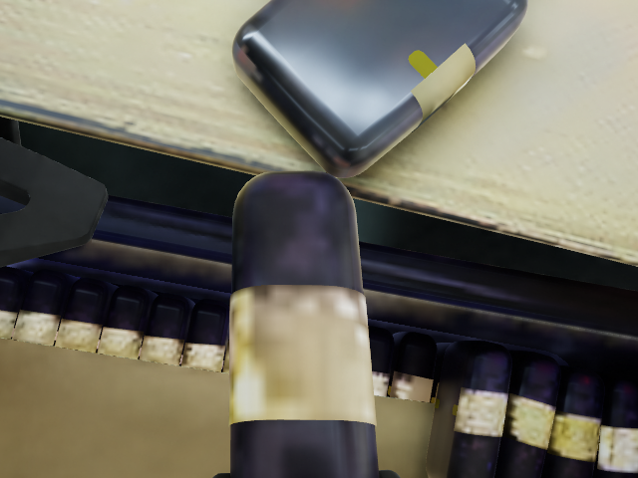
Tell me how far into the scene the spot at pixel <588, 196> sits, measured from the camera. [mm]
I'd estimate 213 mm.

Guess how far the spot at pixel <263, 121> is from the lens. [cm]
About 20.8 cm from the camera.

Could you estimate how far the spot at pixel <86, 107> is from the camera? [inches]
Roughly 8.1 in from the viewpoint.

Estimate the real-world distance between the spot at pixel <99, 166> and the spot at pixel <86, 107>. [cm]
79.3 cm

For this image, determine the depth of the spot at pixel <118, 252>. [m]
Maybe 0.288 m.

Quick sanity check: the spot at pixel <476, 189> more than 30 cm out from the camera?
no

